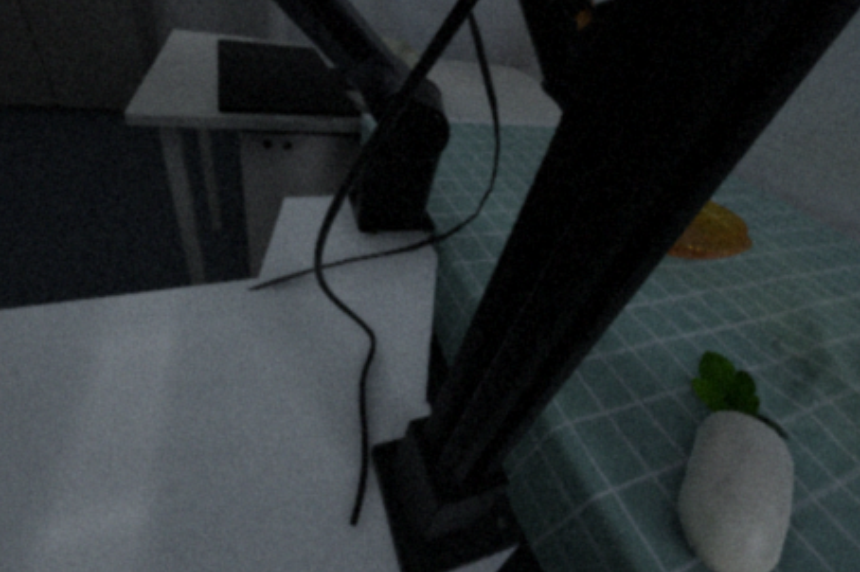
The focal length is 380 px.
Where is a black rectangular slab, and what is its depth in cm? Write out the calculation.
Position in the image: (275, 88)
Endpoints: (218, 76), (336, 80)
Span in the image = sqrt((336 - 218)^2 + (80 - 76)^2) = 118 px
Actual span: about 27.3 cm
Depth = focal length * actual span / span in the image = 380 * 27.3 / 118 = 87.9 cm
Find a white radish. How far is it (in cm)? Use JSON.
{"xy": [716, 523], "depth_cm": 22.4}
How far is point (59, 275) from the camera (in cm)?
122.6
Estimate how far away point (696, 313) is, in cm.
43.3
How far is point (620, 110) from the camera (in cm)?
9.3
